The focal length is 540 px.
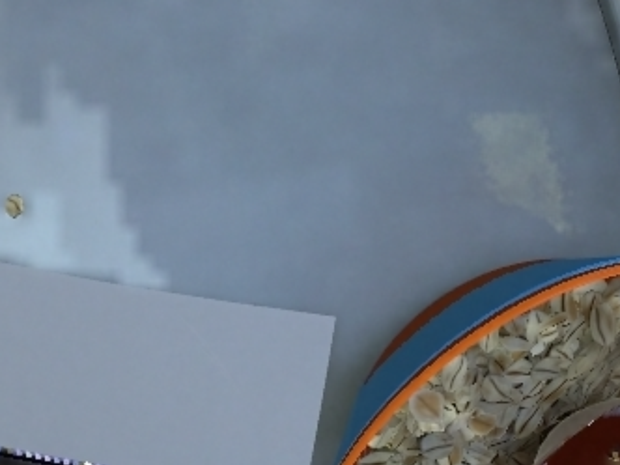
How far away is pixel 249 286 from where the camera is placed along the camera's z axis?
0.129m

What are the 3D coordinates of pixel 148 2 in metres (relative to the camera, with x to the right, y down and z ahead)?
(-0.039, -0.055, 0.117)

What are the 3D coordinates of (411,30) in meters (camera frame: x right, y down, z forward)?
(0.024, -0.047, 0.120)

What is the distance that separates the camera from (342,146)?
0.405 ft

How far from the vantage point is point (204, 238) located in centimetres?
12.7

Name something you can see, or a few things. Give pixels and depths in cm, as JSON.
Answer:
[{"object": "bowl", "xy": [467, 316], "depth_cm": 8.6}]

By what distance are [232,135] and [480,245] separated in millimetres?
65

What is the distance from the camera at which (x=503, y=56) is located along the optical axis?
4.77 inches

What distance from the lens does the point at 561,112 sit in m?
0.124

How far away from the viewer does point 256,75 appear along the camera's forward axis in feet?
0.396

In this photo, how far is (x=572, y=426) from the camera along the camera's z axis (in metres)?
0.102

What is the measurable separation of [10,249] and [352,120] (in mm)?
94

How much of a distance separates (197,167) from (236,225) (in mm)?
16

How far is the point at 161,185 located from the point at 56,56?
4.3cm

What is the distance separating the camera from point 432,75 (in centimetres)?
12.1
